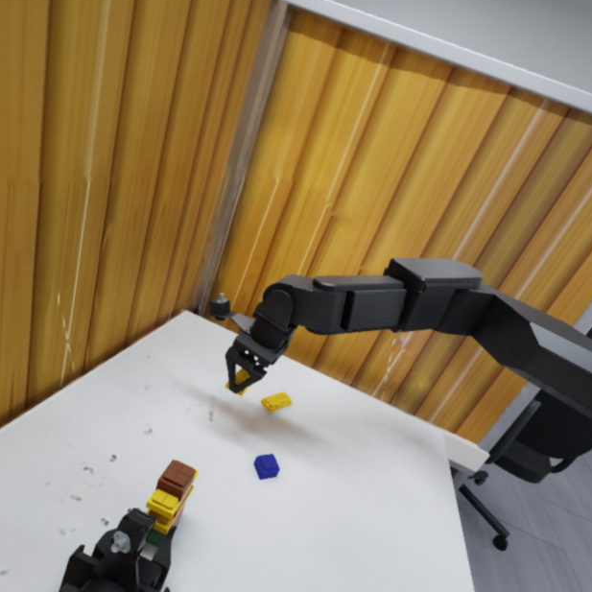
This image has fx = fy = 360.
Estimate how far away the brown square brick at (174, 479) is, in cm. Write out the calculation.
Real span ~ 3.4 cm
Opposite edges: (162, 473), (189, 486)
Span in pixels = sqrt((189 - 162)**2 + (486 - 473)**2) = 30 px
Depth = focal length * real span / span in pixels = 360 * 3.4 / 30 = 40.8 cm
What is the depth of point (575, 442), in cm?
127.1
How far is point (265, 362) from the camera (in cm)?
53.4
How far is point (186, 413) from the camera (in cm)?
66.3
